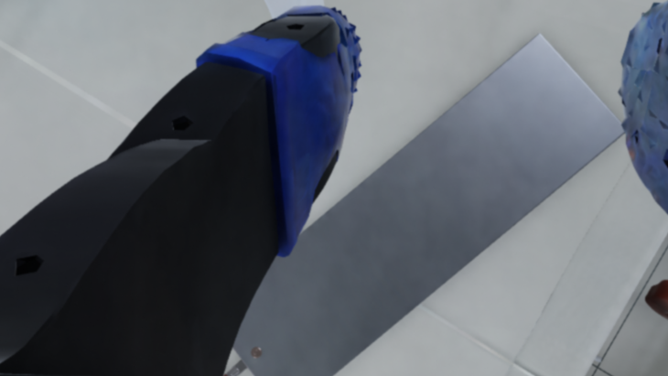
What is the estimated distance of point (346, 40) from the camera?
11.0 cm

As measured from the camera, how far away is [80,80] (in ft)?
0.993

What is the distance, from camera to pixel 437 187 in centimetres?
27.7

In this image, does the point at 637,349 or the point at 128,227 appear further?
the point at 637,349

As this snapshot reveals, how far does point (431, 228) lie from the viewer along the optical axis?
27.7 cm

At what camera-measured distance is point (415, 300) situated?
276mm

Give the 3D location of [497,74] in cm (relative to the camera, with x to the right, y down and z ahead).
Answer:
(5.5, -3.8, 27.5)

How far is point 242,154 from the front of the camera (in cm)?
9.1

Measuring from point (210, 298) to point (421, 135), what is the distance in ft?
0.641

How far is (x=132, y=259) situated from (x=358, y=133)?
0.218 metres

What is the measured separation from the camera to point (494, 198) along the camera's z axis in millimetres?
274

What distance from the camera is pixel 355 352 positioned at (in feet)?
0.915

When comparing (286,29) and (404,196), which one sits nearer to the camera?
(286,29)

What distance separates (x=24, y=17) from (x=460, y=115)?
6.49 inches

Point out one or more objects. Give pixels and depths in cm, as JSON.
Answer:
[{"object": "metal plate", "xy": [423, 203], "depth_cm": 27.8}]

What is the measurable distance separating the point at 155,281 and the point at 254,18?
22.9 cm

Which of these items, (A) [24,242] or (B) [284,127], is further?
(B) [284,127]

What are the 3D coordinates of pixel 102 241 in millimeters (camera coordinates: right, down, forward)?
(-17, 4, 64)
